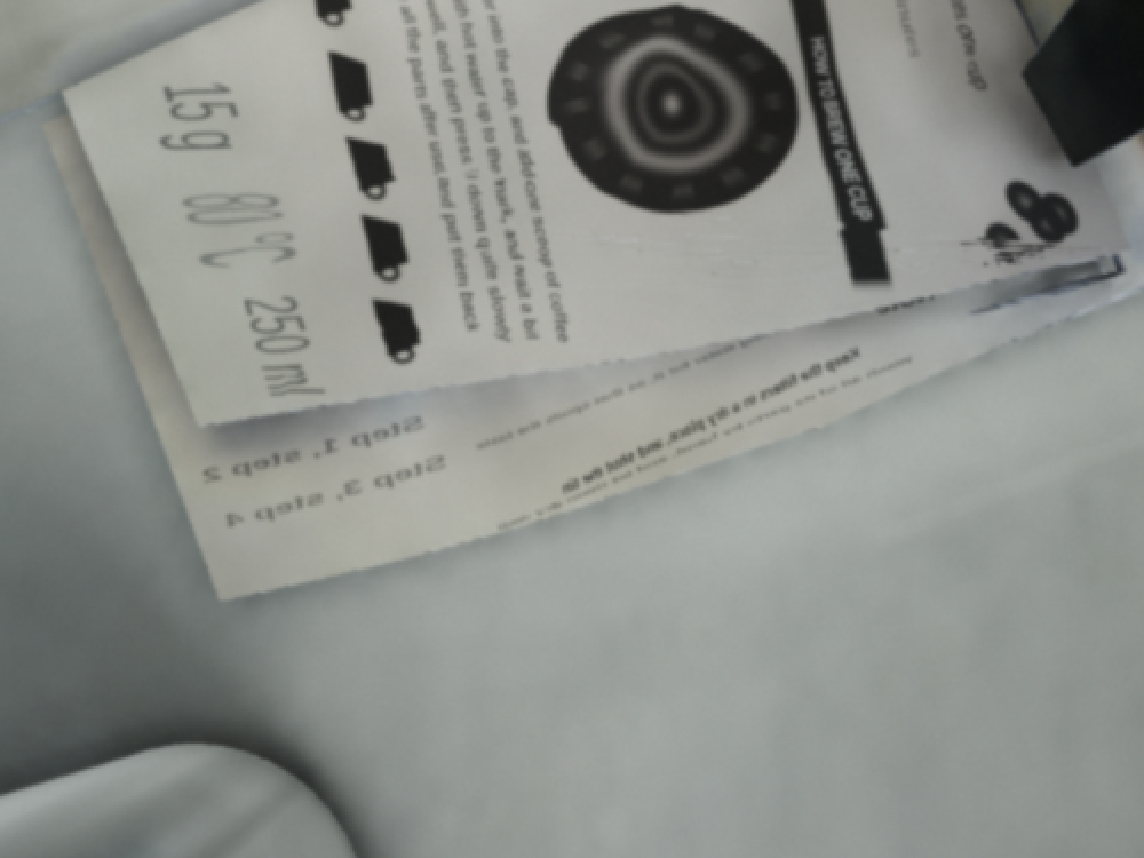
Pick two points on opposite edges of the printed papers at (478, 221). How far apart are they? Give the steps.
Physical size: about 18.6 cm
Edge pixels: (167, 348), (1019, 3)
Size in the image = sqrt((1019 - 167)^2 + (348 - 3)^2) = 919 px
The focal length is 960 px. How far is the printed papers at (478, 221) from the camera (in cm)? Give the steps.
Depth = focal length * physical size / size in the image = 960 * 18.6 / 919 = 19.4 cm
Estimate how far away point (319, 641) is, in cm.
19.6
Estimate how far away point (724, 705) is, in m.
0.187
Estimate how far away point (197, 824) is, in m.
0.148
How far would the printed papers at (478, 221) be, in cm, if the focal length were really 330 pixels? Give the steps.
Depth = focal length * physical size / size in the image = 330 * 18.6 / 919 = 6.7 cm
